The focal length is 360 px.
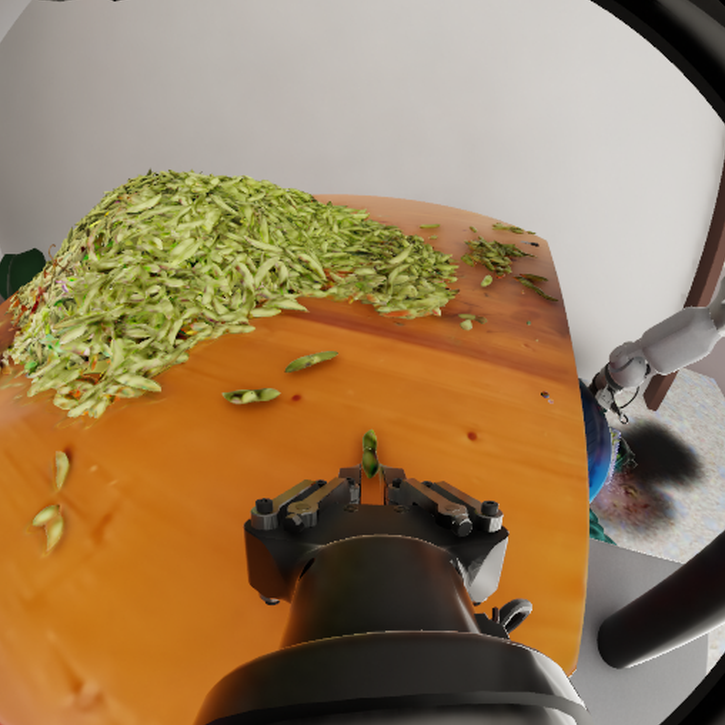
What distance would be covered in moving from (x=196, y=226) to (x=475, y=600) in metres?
0.443

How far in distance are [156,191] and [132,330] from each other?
0.215 meters

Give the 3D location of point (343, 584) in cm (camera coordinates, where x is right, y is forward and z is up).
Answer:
(-0.4, 6.6, -4.6)

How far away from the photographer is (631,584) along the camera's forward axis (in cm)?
53.6

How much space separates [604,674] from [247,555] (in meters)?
0.773

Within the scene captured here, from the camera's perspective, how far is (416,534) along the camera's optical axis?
0.111 metres

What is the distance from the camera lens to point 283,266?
419 mm

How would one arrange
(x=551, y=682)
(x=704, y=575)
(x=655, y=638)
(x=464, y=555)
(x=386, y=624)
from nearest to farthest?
(x=551, y=682)
(x=386, y=624)
(x=464, y=555)
(x=704, y=575)
(x=655, y=638)

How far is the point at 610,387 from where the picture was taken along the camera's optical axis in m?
0.726

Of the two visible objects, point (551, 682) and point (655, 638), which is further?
point (655, 638)

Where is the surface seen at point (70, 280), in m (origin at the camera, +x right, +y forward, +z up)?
(-0.346, 0.329, 0.104)

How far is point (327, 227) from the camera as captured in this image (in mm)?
584

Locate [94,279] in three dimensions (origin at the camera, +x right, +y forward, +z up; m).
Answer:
(-0.308, 0.335, 0.102)

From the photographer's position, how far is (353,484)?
0.158 m

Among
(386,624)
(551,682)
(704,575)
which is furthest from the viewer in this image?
(704,575)

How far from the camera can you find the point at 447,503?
4.79 inches

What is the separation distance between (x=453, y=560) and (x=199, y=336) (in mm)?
337

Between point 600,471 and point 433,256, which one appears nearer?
point 600,471

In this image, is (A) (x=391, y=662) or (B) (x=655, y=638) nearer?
(A) (x=391, y=662)

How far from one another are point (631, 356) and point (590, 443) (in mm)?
338

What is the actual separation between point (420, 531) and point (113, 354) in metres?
0.335

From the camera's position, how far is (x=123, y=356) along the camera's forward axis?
30.8 cm

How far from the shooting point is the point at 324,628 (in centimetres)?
5.3
